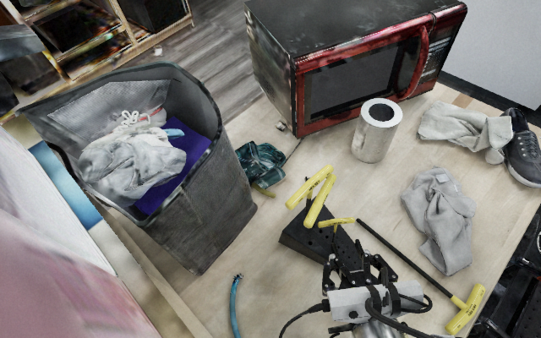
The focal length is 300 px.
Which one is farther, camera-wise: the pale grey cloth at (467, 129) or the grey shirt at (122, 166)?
pale grey cloth

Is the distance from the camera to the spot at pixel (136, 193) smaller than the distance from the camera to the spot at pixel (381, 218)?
Yes

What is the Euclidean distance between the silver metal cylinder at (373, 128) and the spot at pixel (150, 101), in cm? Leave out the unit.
54.3

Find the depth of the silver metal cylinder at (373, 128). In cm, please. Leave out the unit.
73.6

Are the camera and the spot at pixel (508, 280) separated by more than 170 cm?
No

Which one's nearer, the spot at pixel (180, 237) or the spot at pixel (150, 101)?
spot at pixel (180, 237)

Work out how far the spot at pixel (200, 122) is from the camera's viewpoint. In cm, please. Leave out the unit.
76.2

